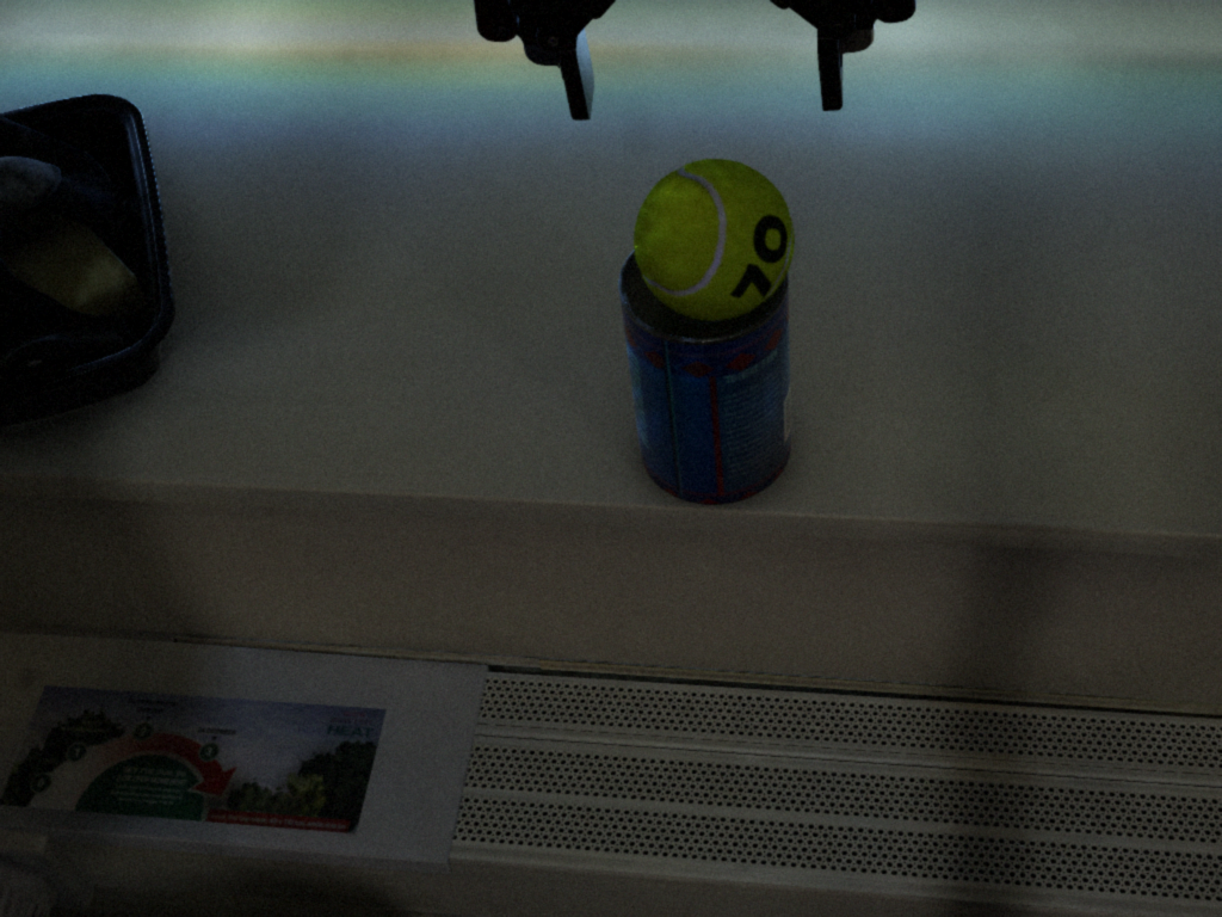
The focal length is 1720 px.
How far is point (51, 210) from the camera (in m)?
0.910
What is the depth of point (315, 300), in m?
0.922
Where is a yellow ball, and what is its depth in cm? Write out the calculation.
Location: (692, 258)
Edges: (644, 281), (783, 198)
Size in the image = sqrt((783 - 644)^2 + (281 - 198)^2) = 162 px
Actual size ≈ 6.6 cm
Distance = focal length * actual size / size in the image = 1720 * 6.6 / 162 = 70.1 cm
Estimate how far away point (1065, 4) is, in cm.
102.1
